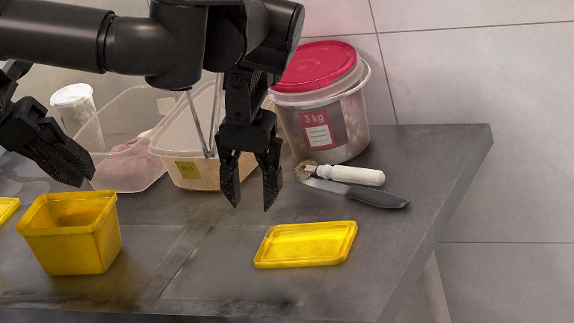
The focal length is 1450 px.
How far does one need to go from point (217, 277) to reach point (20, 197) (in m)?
0.594

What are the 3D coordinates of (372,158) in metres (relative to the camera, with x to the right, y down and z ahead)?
(0.152, -0.006, 2.571)

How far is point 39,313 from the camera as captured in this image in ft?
7.914

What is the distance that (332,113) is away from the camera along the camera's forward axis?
8.276 feet

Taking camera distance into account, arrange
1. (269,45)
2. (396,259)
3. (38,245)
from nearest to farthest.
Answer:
(269,45) < (396,259) < (38,245)

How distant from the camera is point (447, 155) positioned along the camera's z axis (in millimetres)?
2512

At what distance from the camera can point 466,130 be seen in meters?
2.573

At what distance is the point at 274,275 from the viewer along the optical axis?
7.606 feet

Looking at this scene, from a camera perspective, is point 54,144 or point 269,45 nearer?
point 269,45

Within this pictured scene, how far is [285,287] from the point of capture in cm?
228.1

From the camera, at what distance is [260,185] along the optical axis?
258.8cm

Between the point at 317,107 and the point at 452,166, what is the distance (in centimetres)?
25.4

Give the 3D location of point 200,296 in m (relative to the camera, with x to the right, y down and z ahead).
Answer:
(-0.138, 0.216, 2.319)

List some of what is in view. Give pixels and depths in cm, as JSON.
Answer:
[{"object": "clear bucket", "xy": [315, 121], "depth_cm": 252.8}, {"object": "black handled knife", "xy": [365, 196], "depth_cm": 243.8}]

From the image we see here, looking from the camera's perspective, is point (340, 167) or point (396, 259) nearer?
point (396, 259)

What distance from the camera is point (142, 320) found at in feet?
7.633

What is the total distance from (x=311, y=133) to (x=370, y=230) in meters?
0.260

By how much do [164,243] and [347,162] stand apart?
35.8cm
